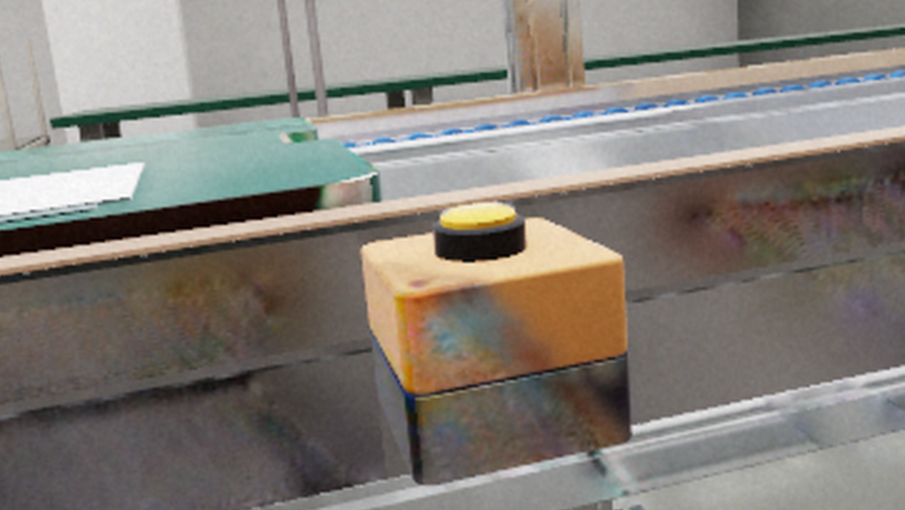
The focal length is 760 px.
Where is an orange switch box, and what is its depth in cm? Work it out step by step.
Location: (448, 326)
Edges: (485, 202), (516, 467)
Apparent span = √((516 − 485)² + (467 − 202)²) = 267 px
Actual span ≈ 8.3 cm
Depth = focal length × actual span ÷ apparent span = 760 × 8.3 ÷ 267 = 23.6 cm
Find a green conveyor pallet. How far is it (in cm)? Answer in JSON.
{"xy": [286, 188], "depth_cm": 31.9}
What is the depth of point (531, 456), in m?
0.232
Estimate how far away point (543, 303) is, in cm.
22.5
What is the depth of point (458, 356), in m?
0.222
